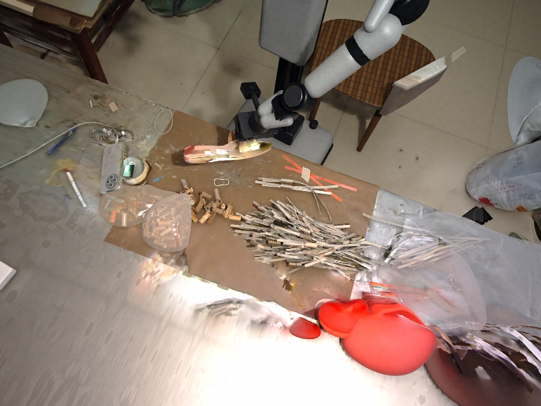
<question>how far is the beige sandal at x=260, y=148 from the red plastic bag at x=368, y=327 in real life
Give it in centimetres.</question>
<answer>54.6 cm</answer>
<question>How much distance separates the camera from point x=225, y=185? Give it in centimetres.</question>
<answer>125.2 cm</answer>
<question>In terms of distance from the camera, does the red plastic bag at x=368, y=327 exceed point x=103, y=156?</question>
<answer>No</answer>
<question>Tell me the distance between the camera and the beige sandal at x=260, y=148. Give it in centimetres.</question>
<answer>115.5 cm</answer>
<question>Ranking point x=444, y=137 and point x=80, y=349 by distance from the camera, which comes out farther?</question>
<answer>Point x=444, y=137</answer>
